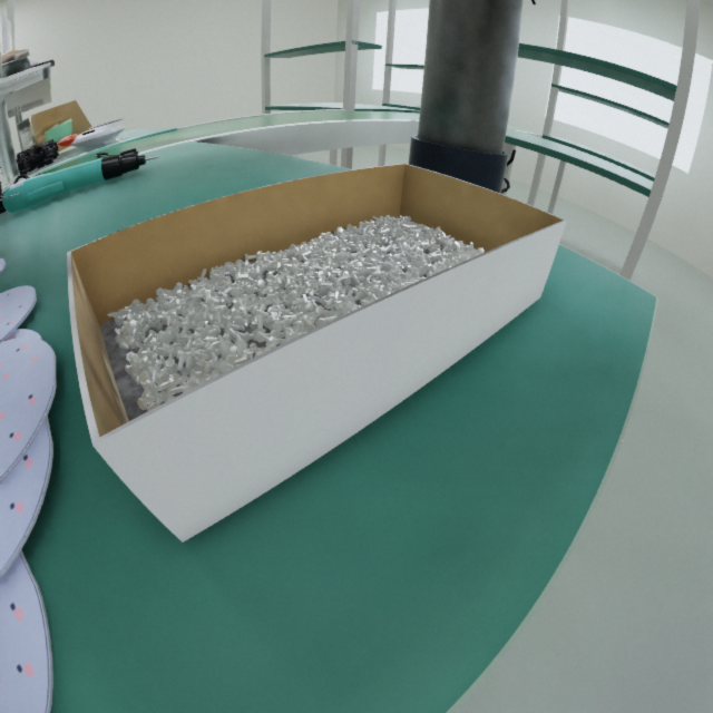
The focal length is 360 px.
Prompt: How far off is the point at 460,142 from the point at 183,299 (millimeters)?
Response: Somewhere around 459 millimetres.

Prompt: Distance of the point at 195,462 from the lens (millimeters)?
Response: Estimated at 62 millimetres.

Prompt: Pick the farther one: the point at 340,435 or the point at 221,225.
Response: The point at 221,225 lies farther out.

Prompt: Please tell me the depth of the point at 460,142 as seen from the camera. I need it in millimeters.
Response: Looks like 424 millimetres.

Prompt: Give me the range from the camera to the point at 271,457. I need it in millimeters.
Response: Roughly 79 millimetres.

Prompt: is the point at 410,357 behind the point at 183,299 depth-wise
Reply YES or NO.
Response: NO

